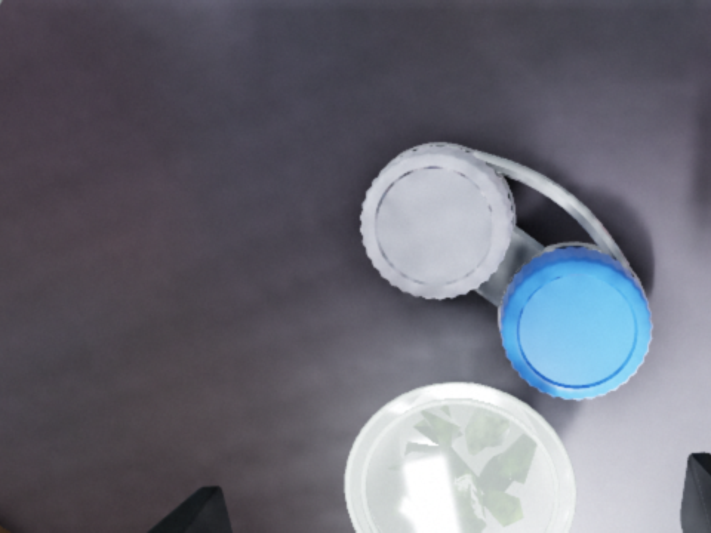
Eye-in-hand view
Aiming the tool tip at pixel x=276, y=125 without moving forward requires 0.035 m left and 0.040 m up.
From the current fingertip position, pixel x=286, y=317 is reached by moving 0.035 m left, 0.000 m up and 0.055 m forward.
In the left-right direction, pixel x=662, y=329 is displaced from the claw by 0.045 m right.
